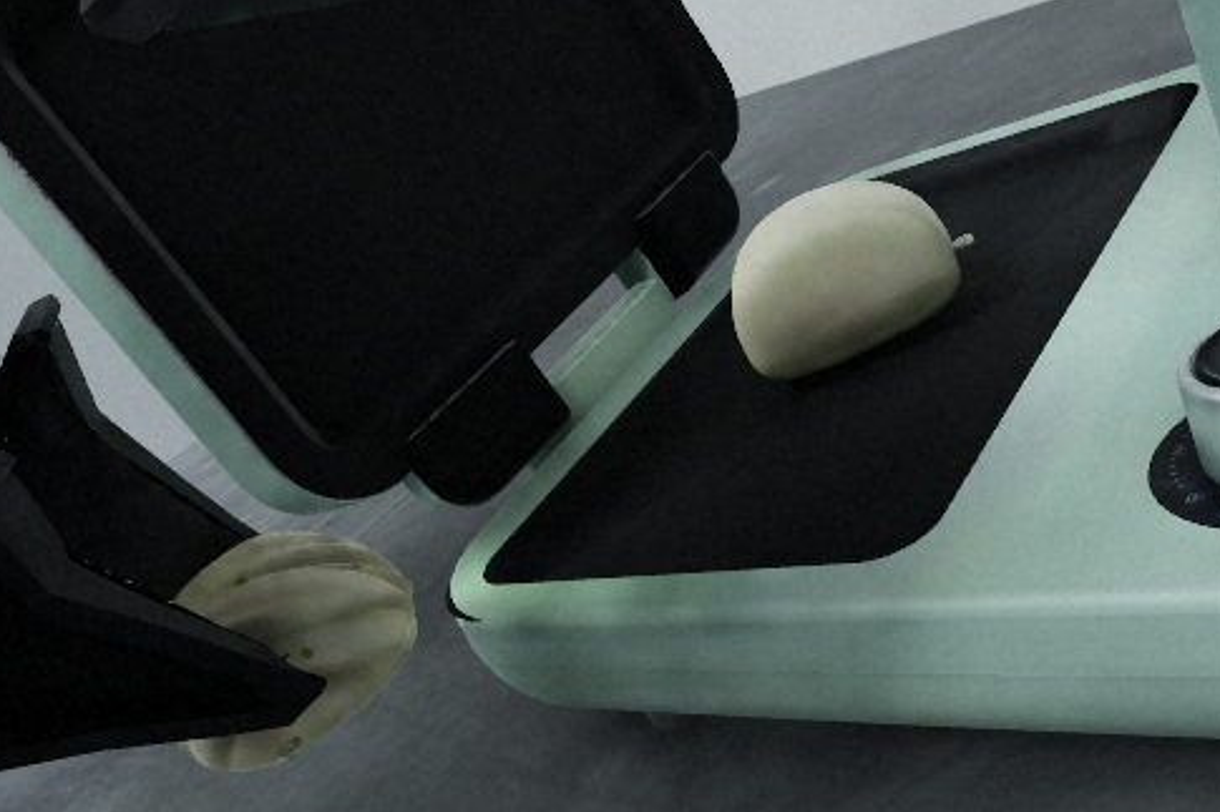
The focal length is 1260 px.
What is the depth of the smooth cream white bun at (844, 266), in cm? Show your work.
Real span ≈ 6.1 cm
Endpoints: (734, 322), (940, 219)
Span in the image = √((940 - 734)² + (322 - 219)²) = 230 px
Depth = focal length · real span / span in the image = 1260 · 6.1 / 230 = 33.4 cm
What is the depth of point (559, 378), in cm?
40.7
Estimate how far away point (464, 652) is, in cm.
45.2
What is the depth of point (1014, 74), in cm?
66.7
